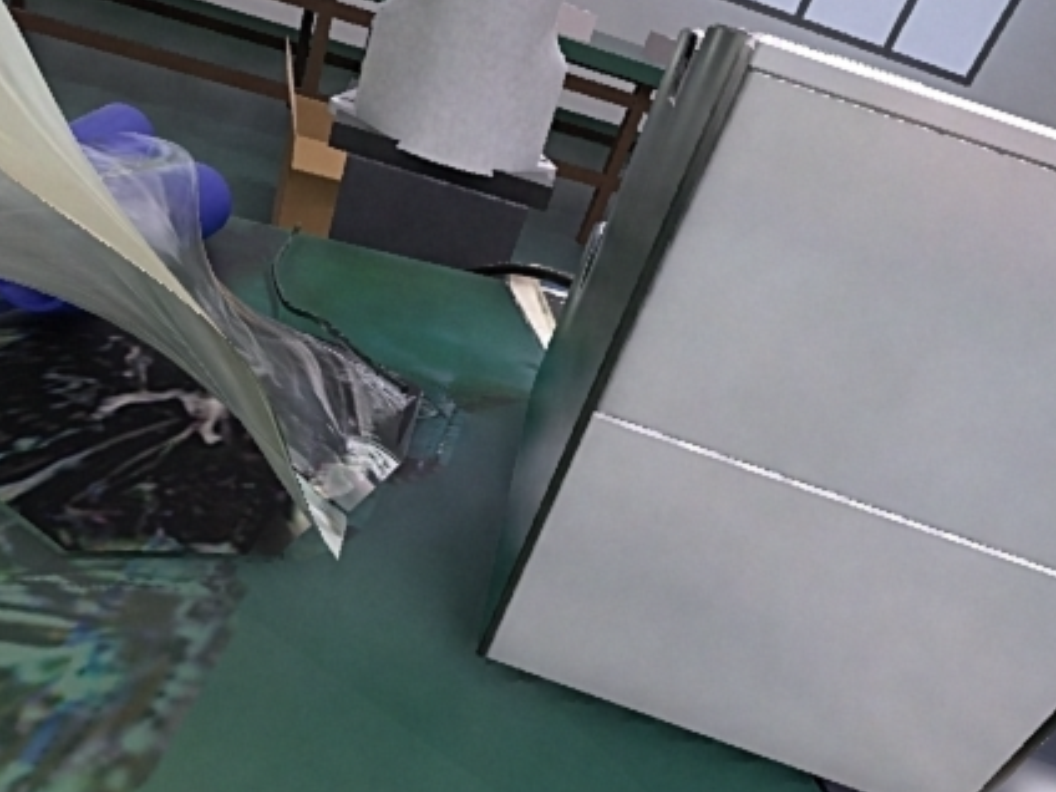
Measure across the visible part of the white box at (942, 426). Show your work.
Physical span ≈ 14.8 cm
Endpoints: (817, 776), (1049, 127)
Span in the image = √((1049 - 817)² + (776 - 127)²) = 689 px
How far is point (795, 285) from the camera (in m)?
0.158
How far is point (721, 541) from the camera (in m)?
0.187
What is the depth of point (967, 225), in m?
0.148
